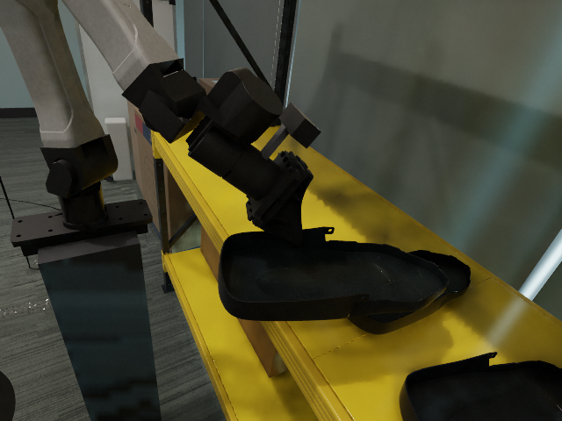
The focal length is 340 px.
Prompt: Identify the one closer to the camera: the spot at pixel column 46, row 336 or the black plastic housing seen at column 316, row 279.
Response: Looks like the black plastic housing seen at column 316, row 279.

Prompt: From the camera's point of view, is the spot at pixel column 159, row 180 or the spot at pixel column 486, row 355 farther away?
Response: Farther: the spot at pixel column 159, row 180

Prompt: Work out which of the spot at pixel column 313, row 381 and the spot at pixel column 174, row 364 is closer to the camera.
Response: Pretty sure it's the spot at pixel column 313, row 381.

Prompt: Depth to the spot at pixel column 115, row 338, please. Report lengths in inches. Round it.
Response: Roughly 25 inches from the viewpoint.

Prompt: camera to the spot at pixel column 370, row 241 distance pls
Report lengths in inches. Round it.
Response: 30 inches, roughly.

Prompt: Roughly how far is the spot at pixel column 370, row 241 from the black plastic housing seen at column 316, row 279 in the actual scene in inches? Round it.
Response: Approximately 13 inches.

